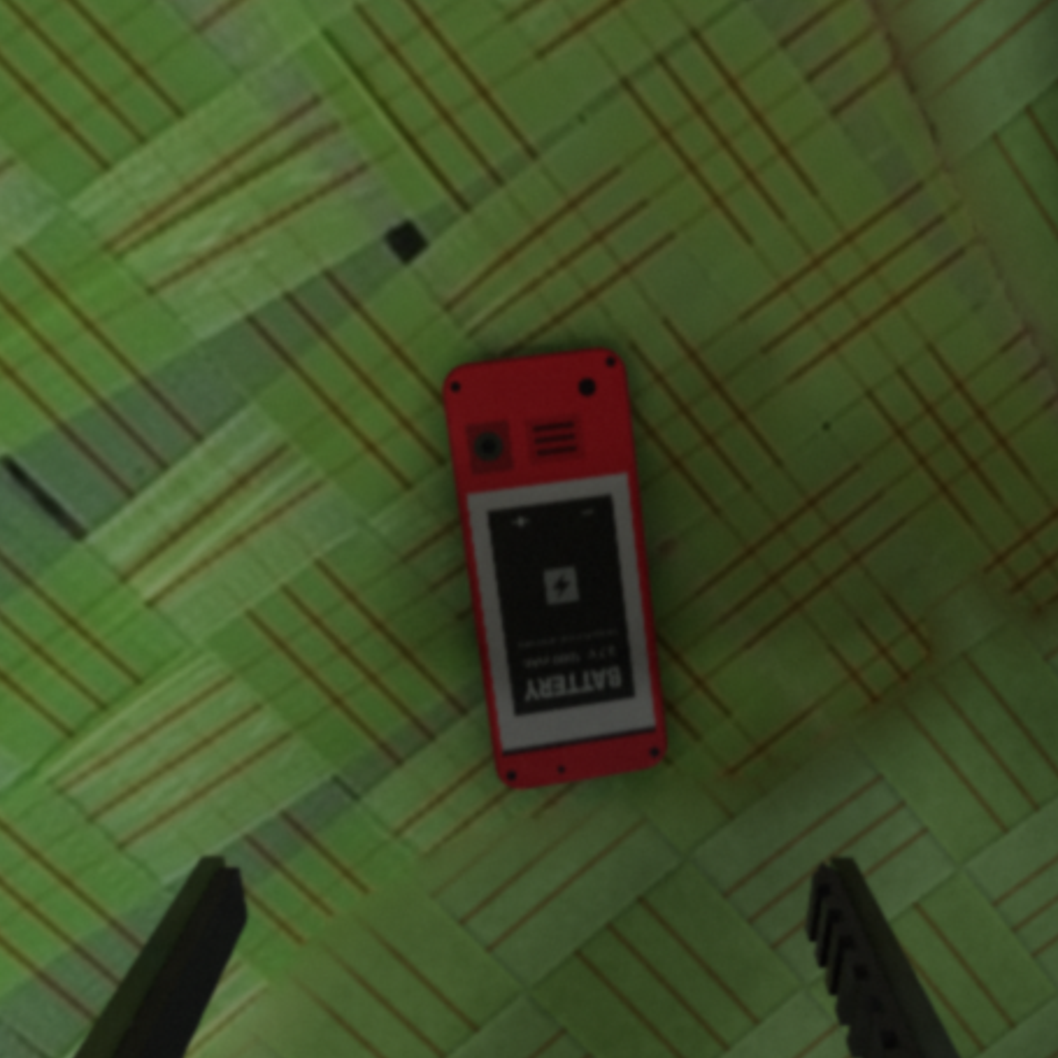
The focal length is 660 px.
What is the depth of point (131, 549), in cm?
17.0
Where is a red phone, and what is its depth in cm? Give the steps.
Location: (517, 517)
Opposite edges: (530, 355), (590, 778)
Size in pixels = sqrt((590 - 530)^2 + (778 - 355)^2) = 427 px
Physical size: about 11.1 cm
Depth = focal length * physical size / size in pixels = 660 * 11.1 / 427 = 17.2 cm
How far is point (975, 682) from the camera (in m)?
0.19
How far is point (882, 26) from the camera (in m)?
0.17
